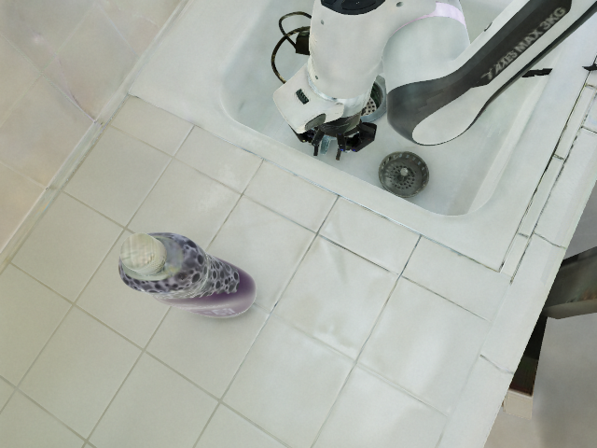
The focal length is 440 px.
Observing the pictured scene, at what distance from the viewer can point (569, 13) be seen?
0.357 metres

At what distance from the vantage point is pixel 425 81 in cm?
43.9

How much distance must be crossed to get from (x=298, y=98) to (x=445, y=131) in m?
0.195

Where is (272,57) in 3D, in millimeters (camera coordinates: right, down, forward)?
(-36, -235, 621)

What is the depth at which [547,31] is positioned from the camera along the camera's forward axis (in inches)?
14.46

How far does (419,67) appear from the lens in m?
0.449

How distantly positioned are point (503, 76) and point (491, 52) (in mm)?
34

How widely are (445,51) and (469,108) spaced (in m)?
0.063

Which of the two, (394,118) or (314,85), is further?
(314,85)

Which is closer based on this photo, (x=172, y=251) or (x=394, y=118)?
(x=172, y=251)

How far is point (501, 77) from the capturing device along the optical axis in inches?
16.25

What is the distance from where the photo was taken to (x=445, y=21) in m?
0.460

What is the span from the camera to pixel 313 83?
54.7 cm

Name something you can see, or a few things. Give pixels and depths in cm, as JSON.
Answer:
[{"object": "purple bottle", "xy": [187, 265], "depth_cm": 33.2}, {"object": "sink strainer", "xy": [401, 179], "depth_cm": 74.4}]

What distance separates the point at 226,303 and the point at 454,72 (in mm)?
313

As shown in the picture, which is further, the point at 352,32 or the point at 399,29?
the point at 399,29

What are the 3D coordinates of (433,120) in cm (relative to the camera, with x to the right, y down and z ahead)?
(13.8, -10.6, 45.1)

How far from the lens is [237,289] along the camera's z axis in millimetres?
422
